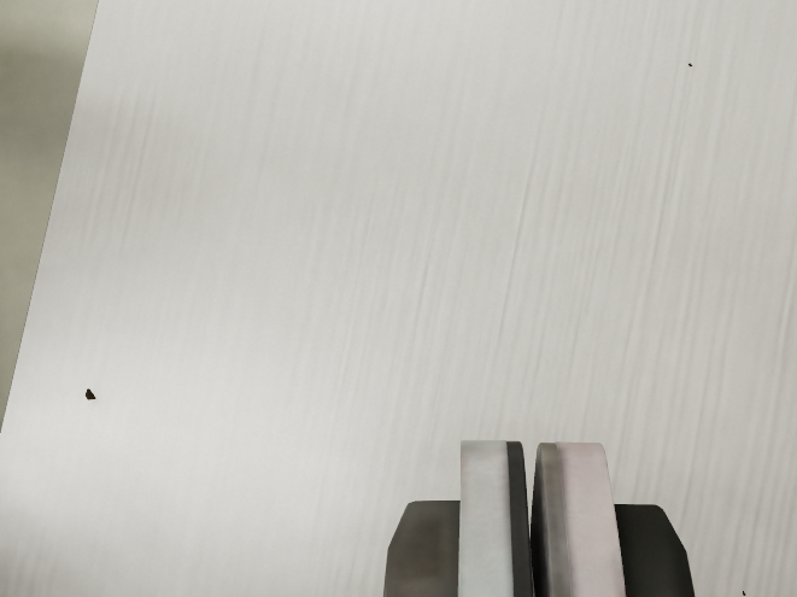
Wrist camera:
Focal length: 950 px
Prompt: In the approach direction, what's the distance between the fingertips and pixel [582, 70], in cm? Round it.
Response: 19 centimetres

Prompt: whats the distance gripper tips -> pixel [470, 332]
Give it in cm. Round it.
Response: 17 centimetres

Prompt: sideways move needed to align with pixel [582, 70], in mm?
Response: right by 29 millimetres

